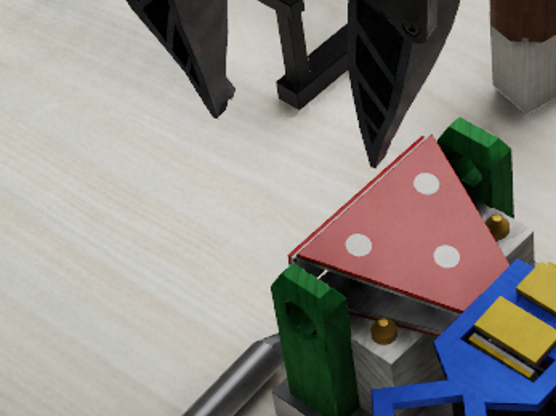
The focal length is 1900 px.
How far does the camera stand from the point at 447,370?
1.585 ft

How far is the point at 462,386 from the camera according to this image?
0.479 meters

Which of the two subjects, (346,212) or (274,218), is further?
(274,218)

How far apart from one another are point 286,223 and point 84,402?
89 mm

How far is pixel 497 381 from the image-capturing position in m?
0.478

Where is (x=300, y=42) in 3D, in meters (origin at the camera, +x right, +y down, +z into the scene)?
(0.007, -0.054, 0.618)

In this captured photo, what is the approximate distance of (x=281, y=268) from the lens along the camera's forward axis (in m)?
0.586

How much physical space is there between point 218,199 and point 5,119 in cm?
8.8

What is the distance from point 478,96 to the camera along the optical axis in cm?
62.7

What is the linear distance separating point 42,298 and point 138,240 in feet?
0.119

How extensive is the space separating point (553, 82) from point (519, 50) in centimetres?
2.2

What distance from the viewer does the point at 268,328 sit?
57.0 centimetres

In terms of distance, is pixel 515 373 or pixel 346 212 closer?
pixel 515 373

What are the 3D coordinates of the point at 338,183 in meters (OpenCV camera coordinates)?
(0.019, -0.008, 0.608)

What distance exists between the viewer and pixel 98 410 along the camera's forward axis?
1.827ft

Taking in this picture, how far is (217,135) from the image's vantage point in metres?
0.630

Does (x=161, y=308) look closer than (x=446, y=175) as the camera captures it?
No
